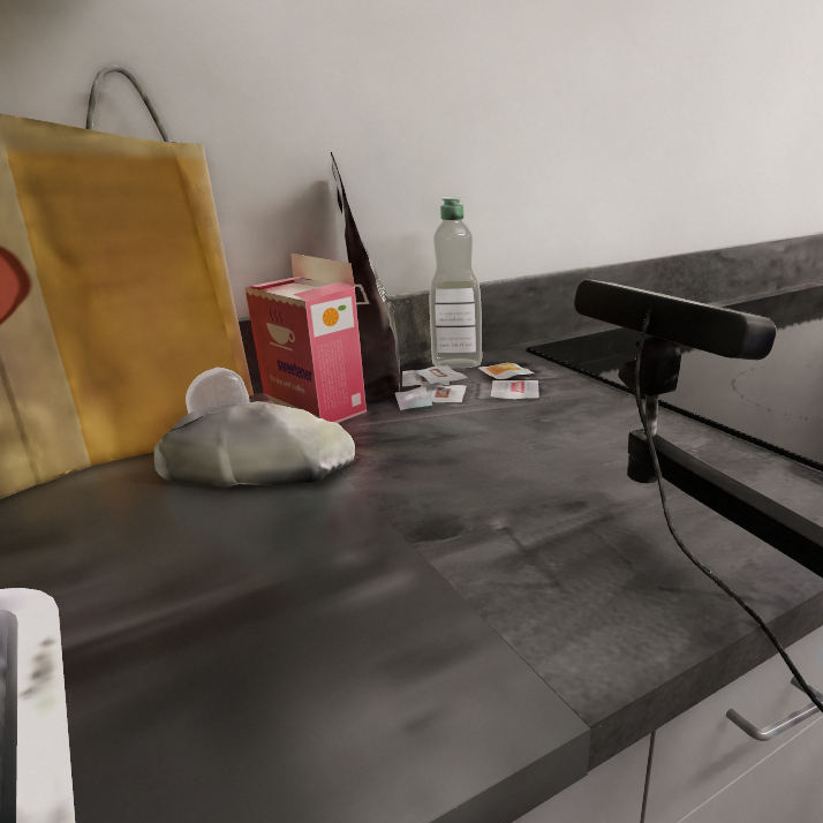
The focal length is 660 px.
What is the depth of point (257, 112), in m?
0.760
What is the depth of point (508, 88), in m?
0.918
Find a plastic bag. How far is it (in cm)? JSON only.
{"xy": [220, 436], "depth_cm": 60.6}
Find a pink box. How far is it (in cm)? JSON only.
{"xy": [310, 311], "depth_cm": 69.5}
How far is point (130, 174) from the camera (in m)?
0.624
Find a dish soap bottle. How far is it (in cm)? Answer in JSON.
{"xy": [455, 342], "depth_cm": 91.5}
